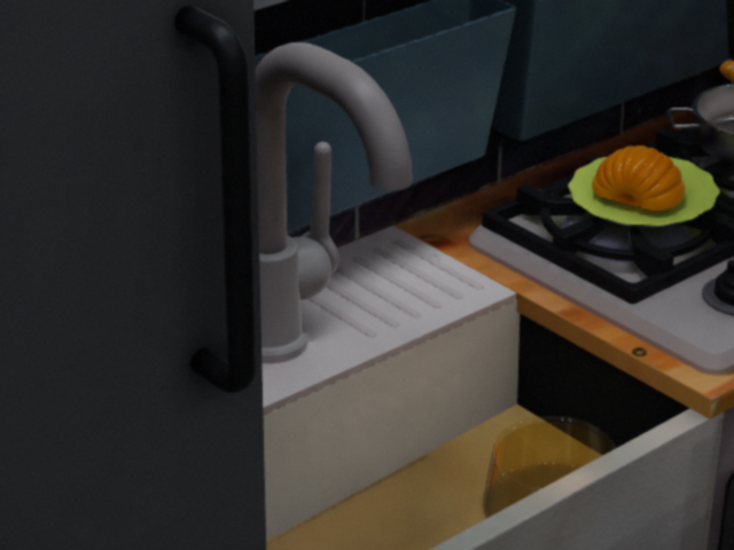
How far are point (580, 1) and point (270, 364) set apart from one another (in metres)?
0.358

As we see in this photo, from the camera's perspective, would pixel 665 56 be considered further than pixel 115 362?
Yes

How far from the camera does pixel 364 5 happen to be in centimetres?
124.8

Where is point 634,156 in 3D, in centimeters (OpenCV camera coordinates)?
(18.6, -8.3, 128.8)

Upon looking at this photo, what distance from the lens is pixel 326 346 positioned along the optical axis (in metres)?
1.204

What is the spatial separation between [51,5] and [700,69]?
0.839m

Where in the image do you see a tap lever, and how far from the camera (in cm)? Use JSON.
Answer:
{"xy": [323, 196], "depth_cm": 118.5}

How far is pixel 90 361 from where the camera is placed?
2.669 ft

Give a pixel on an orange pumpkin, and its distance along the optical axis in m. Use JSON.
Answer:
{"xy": [646, 172], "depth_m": 1.278}

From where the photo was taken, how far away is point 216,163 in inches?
32.19

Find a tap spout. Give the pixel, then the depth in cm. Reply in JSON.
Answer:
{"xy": [276, 73], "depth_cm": 108.1}

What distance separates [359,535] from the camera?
1191 mm

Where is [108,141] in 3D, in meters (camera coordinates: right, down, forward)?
(-0.108, -0.056, 0.773)

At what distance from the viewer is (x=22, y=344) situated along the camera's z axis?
2.574ft

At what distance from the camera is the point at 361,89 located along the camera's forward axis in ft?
3.393

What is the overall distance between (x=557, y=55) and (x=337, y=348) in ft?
0.953

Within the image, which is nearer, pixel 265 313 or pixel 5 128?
pixel 5 128

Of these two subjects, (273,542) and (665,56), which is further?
(665,56)

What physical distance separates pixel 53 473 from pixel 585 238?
0.550 metres

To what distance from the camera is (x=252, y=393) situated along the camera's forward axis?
89.1cm
